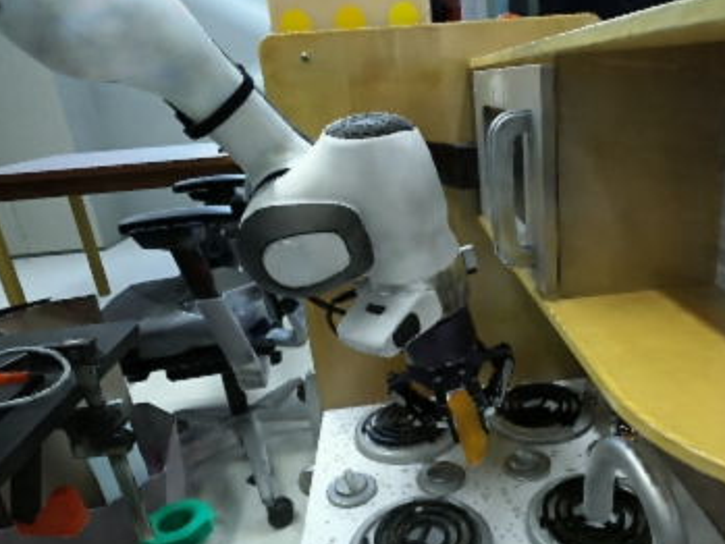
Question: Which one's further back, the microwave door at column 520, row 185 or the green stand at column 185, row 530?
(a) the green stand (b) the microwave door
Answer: a

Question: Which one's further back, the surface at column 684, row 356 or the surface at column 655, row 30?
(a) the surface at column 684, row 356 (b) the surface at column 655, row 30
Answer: a

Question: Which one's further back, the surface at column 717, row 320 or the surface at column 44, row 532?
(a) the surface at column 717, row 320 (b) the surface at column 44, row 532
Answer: b

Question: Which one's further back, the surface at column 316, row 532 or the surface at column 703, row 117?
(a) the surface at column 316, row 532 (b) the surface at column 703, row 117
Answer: a

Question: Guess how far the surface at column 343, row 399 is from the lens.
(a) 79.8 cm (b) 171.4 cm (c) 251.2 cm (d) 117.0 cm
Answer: a

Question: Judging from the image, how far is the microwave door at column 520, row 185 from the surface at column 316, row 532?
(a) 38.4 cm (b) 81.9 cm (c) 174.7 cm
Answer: a

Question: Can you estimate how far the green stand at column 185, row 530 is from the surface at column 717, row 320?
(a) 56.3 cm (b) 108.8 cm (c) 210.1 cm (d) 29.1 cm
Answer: b

